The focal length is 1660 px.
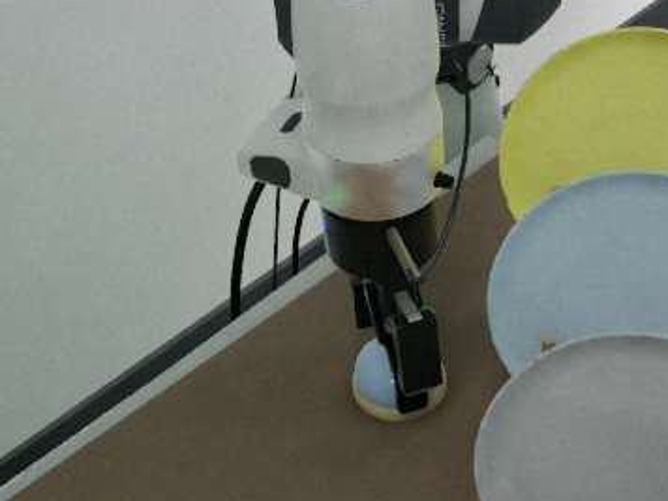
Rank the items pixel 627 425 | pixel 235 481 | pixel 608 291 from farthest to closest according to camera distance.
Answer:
pixel 235 481, pixel 608 291, pixel 627 425

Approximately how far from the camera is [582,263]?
1056mm

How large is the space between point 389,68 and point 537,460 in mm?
254

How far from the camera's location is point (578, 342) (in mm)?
960

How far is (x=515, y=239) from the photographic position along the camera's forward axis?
41.35 inches

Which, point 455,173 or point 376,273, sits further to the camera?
point 455,173

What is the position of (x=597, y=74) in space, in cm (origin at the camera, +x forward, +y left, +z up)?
(110.6, -17.6, 11.8)

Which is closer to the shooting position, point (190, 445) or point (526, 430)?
point (526, 430)

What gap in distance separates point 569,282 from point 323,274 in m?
0.278

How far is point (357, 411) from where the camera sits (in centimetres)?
117.7

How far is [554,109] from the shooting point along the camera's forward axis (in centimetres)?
112.1

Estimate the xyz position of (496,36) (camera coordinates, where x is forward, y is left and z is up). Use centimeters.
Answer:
(105.1, -10.3, 13.5)

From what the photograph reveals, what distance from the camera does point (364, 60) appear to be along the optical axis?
0.955 meters

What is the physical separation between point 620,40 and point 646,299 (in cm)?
17.3

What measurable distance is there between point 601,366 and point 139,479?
35.0cm

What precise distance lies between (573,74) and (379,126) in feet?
0.599

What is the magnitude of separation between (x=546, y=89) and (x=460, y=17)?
108mm

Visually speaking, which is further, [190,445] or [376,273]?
[190,445]

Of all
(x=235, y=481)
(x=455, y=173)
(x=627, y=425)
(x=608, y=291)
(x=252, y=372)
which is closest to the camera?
(x=627, y=425)

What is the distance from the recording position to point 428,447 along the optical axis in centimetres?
114.6

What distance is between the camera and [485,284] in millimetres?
1263

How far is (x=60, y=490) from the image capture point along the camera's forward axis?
1.148 meters

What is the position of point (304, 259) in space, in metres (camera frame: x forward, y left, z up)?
(2.319, 0.040, -0.013)
